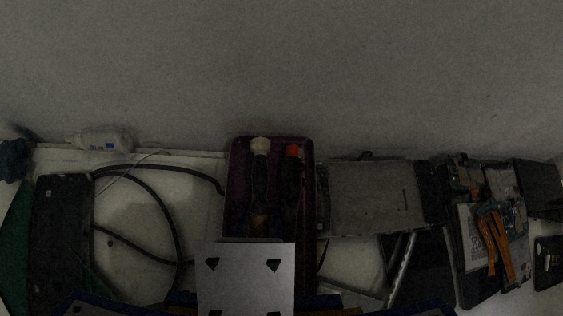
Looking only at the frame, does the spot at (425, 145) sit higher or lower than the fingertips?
Higher
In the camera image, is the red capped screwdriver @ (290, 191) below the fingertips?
No
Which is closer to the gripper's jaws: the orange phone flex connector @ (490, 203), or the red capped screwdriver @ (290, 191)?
The red capped screwdriver
